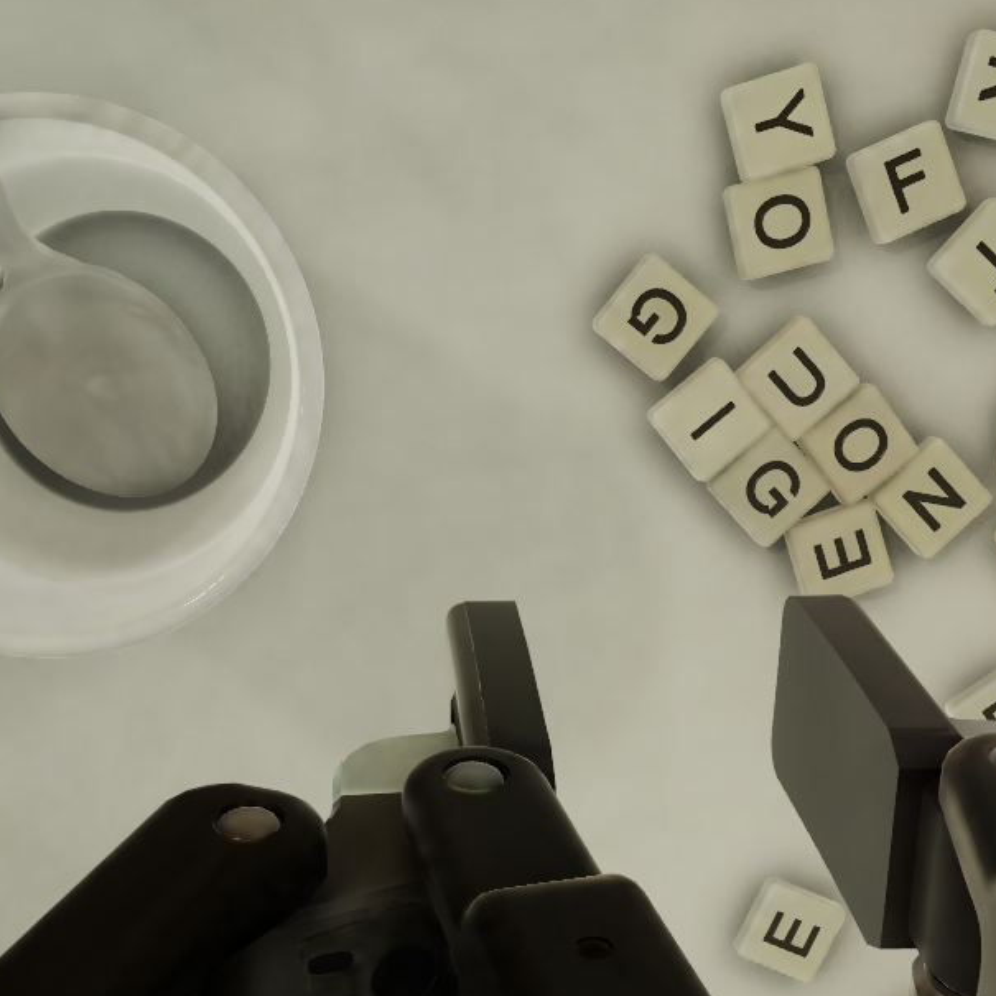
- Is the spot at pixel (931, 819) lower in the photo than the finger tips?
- Yes.
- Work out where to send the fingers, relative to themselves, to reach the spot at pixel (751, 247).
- 5 centimeters to the right, 2 centimeters up and 16 centimeters forward.
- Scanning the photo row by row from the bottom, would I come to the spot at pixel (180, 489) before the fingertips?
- No.
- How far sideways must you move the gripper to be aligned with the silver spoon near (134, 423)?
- 8 centimeters to the left.
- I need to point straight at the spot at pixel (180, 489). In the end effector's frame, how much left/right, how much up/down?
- 7 centimeters to the left and 3 centimeters down.
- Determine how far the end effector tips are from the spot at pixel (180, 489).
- Roughly 17 centimeters.
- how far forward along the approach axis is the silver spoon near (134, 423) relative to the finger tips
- Roughly 15 centimeters.
